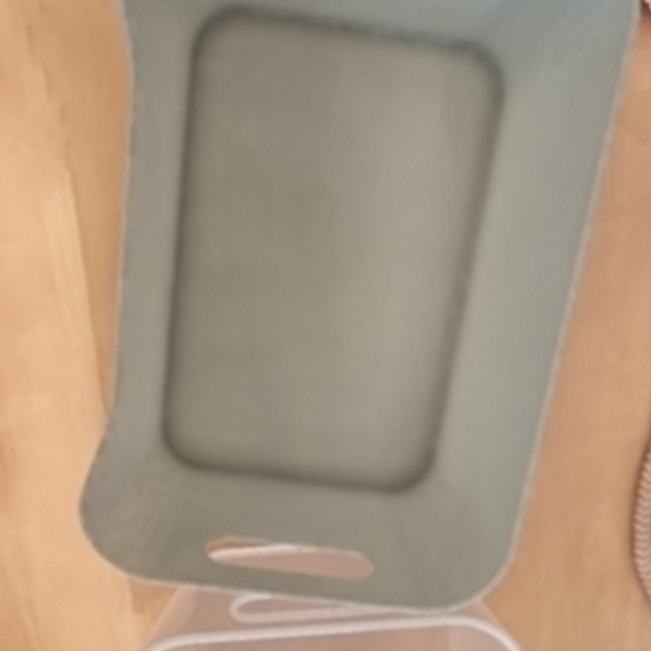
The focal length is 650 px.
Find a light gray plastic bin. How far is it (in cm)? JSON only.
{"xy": [328, 318], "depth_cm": 26.4}
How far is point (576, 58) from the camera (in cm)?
19.1
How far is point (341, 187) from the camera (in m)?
0.251
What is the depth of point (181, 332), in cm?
26.5
